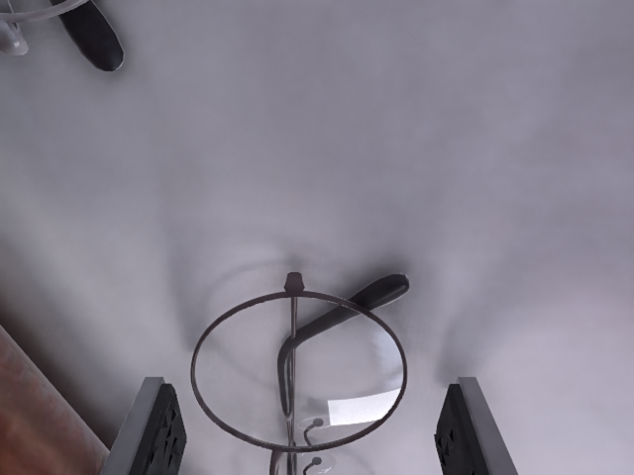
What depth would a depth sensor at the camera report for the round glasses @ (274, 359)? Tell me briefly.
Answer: Around 10.0 cm.
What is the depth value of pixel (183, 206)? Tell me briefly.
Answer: 9.2 cm or so.
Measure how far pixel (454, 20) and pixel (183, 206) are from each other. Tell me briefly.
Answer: Roughly 6.2 cm in a straight line.
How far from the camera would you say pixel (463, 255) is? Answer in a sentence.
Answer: I'd estimate 9.0 cm.
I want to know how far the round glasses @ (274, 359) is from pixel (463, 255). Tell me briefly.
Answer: roughly 4.8 cm
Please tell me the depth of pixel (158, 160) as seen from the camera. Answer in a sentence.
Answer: That's 8.6 cm.
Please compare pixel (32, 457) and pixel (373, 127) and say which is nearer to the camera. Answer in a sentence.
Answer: The closer one is pixel (373, 127).
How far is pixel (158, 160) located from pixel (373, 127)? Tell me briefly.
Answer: Around 4.3 cm, point to point.
